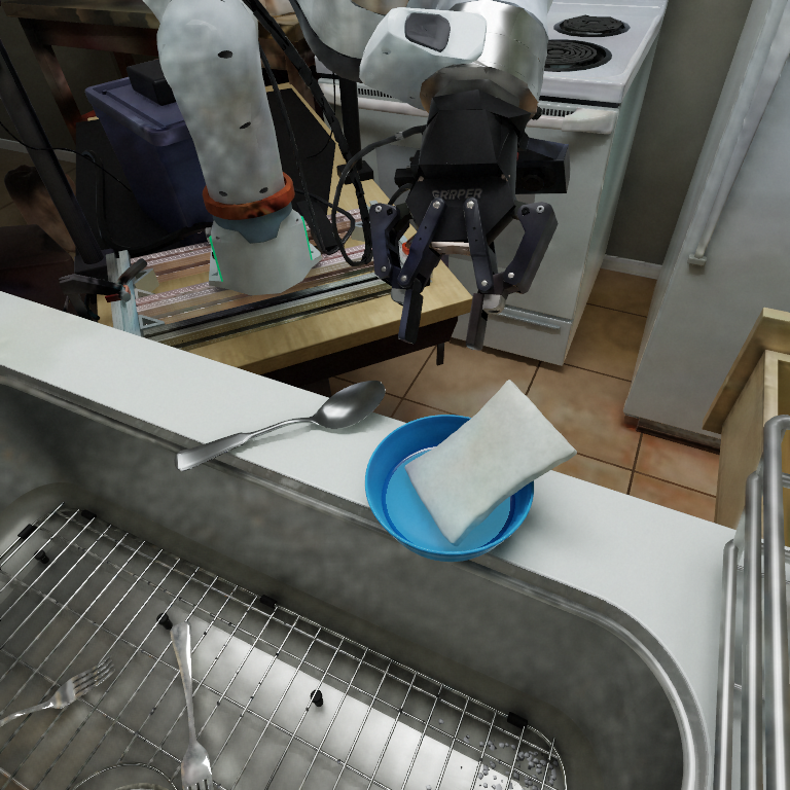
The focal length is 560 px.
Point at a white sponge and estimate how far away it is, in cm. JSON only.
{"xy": [462, 470], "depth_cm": 39.1}
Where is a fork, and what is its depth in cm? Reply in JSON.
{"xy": [193, 764], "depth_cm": 48.4}
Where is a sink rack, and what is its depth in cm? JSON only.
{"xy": [162, 619], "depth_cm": 59.2}
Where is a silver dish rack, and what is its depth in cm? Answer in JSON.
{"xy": [778, 674], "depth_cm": 21.6}
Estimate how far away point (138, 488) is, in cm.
60.3
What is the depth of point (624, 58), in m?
1.275
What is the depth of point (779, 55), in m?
0.893
